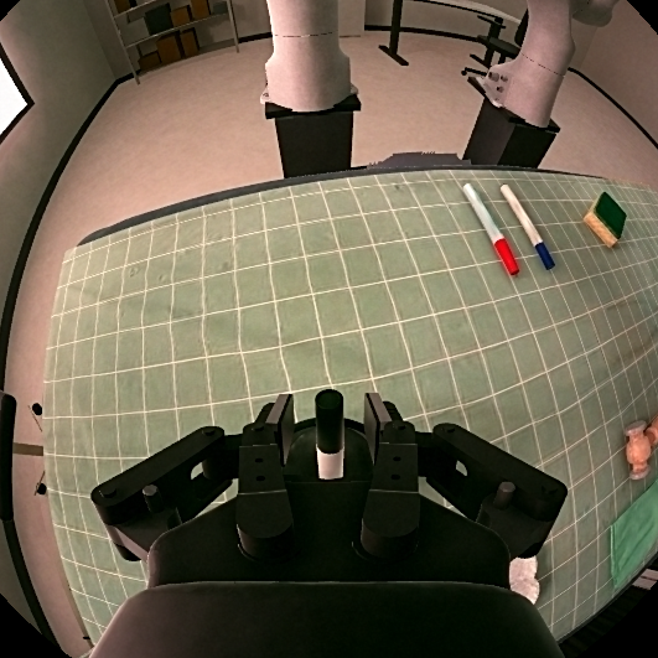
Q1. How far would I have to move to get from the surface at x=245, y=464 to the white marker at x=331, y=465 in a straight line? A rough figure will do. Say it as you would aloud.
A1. ten centimetres

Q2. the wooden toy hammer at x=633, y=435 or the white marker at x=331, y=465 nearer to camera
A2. the white marker

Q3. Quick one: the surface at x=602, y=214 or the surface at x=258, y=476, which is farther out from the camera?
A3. the surface at x=602, y=214

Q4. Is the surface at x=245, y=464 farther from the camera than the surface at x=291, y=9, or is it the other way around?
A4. the surface at x=291, y=9

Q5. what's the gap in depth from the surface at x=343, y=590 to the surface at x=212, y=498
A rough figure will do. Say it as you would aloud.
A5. seven centimetres

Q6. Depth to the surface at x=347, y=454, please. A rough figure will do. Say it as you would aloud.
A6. twenty-five centimetres

